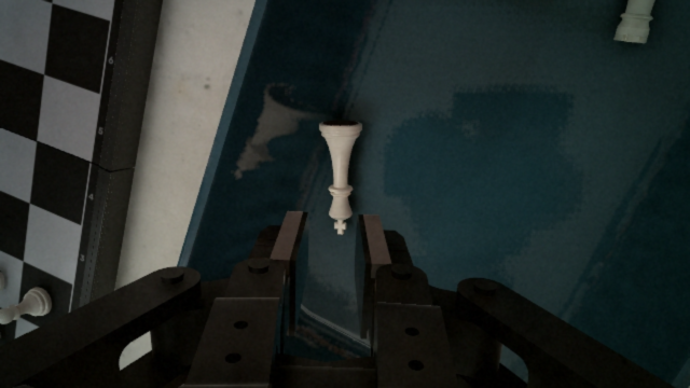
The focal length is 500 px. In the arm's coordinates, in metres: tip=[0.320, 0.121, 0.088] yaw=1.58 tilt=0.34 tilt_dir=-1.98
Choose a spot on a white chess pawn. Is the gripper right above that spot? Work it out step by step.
White chess pawn: at (35, 296)
Where the gripper would land: (384, 204)
Gap right in the image ~ -0.187 m
Gap up in the image ~ -0.068 m
Image right, in the arm's axes = (cos(yaw), sin(yaw)) = (cos(1.58), sin(1.58)) = (-0.009, 1.000)
Image up, in the arm's axes = (-sin(yaw), cos(yaw)) = (-1.000, -0.009)
Move = gap right * image right + gap up * image up = -0.187 * (-0.009, 1.000) + (-0.068) * (-1.000, -0.009) = (0.070, -0.186) m
New position = tip + move = (0.320, 0.121) + (0.070, -0.186) = (0.390, -0.065) m
Distance to move = sqrt(0.070**2 + (-0.186)**2) = 0.199 m
Lined up (within 0.02 m)? 0.199 >= 0.02, so no
